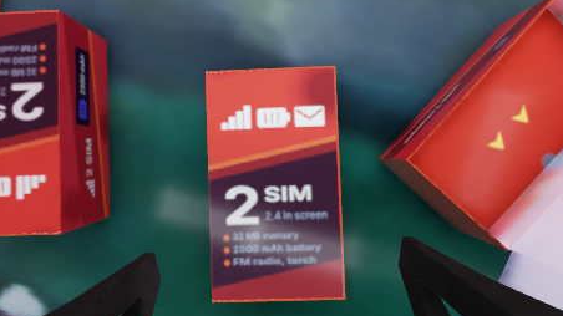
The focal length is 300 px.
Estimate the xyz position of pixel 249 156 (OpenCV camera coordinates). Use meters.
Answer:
(-0.020, -0.002, 0.181)

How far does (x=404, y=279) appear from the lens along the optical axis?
0.356 ft

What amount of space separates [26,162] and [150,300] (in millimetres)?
145

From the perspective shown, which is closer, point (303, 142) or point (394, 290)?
point (303, 142)

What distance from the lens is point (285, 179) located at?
181 mm

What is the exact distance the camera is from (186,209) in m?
0.23

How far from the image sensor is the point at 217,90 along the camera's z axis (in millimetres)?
180

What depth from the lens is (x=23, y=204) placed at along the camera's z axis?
18.1cm

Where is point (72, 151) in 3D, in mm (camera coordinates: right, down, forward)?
(-138, -5, 192)

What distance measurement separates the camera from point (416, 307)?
10.0 centimetres

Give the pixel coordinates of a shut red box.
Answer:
[247,123]

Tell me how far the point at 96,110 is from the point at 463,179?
0.27m

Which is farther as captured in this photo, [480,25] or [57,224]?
[480,25]

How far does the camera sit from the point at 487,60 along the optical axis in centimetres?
19.4

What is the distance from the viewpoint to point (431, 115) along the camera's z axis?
0.673 feet

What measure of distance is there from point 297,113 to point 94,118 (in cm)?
15.2

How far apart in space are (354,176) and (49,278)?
0.835ft

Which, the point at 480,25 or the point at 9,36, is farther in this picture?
the point at 480,25
